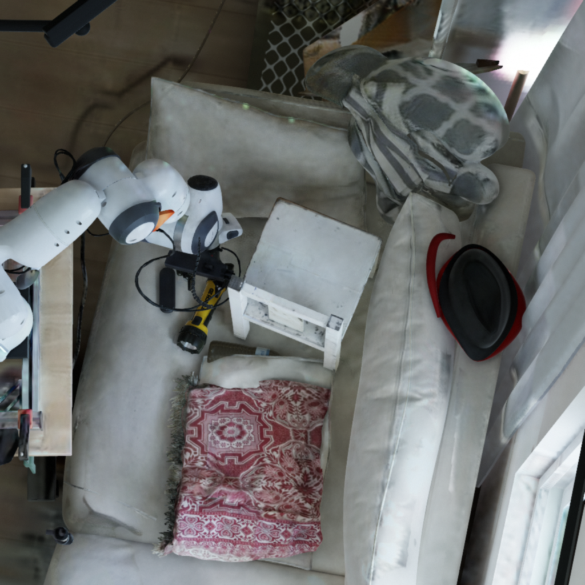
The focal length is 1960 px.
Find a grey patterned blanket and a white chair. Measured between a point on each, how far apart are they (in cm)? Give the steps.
Grey patterned blanket: at (467, 108), depth ≈ 447.4 cm
White chair: at (324, 272), depth ≈ 450.9 cm
Offset across the image ≈ 49.4 cm
Depth offset = 450.9 − 447.4 = 3.5 cm
Distance = √(offset across the image² + depth offset²) = √(49.4² + 3.5²) = 49.5 cm
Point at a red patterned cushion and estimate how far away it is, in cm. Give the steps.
Position in the image: (227, 499)
Opposite edges: (235, 562), (252, 388)
Size in the image = √((252 − 235)² + (562 − 388)²) = 175 px
Actual size ≈ 41.2 cm
Distance from the camera = focal length × actual size ÷ size in the image = 1960 × 41.2 ÷ 175 = 461.4 cm
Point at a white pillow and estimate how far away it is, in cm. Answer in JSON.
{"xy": [301, 369], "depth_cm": 469.2}
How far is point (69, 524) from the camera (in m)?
4.643
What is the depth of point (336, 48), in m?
4.775
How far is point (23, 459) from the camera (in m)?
4.258
